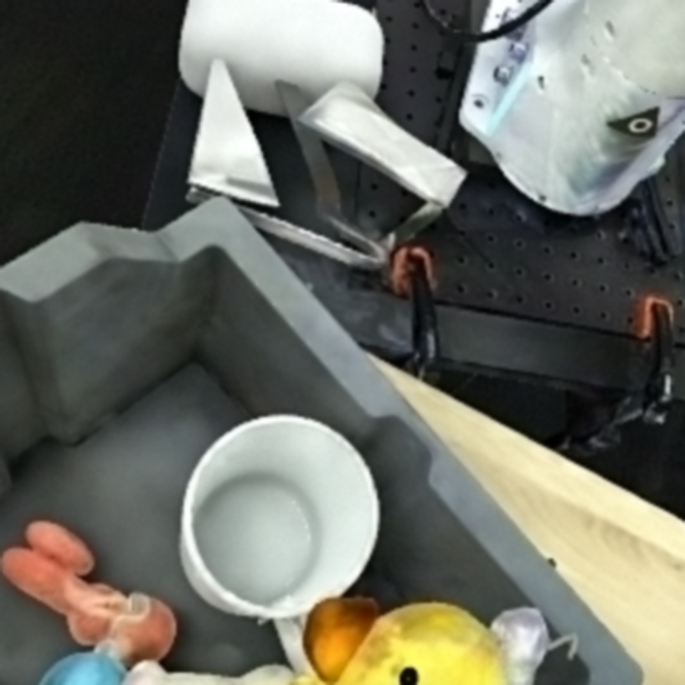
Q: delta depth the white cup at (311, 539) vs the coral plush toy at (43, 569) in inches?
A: About 2.3 inches further away.
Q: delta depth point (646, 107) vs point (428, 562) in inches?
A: About 5.8 inches further away.
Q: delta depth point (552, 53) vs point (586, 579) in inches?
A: About 3.7 inches further away.
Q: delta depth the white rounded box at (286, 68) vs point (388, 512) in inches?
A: About 8.3 inches further away.
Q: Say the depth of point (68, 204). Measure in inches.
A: Close to 56.0 inches.
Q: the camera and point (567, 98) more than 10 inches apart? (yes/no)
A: Yes.
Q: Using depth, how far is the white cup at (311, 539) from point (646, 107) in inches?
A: Close to 14.1 inches.
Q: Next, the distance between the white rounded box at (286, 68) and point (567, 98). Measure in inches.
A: Around 8.2 inches.
